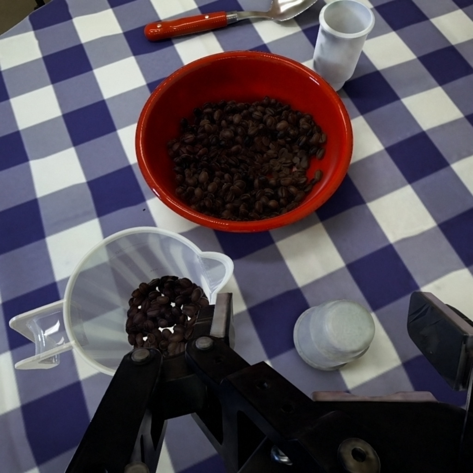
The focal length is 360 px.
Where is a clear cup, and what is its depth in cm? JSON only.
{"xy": [88, 319], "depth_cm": 21.6}
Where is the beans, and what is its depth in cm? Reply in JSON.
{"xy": [163, 313], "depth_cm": 26.3}
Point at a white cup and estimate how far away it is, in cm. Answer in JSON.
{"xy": [331, 343], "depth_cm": 20.2}
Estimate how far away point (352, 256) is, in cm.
29.1
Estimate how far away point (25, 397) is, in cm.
25.7
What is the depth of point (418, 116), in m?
0.340
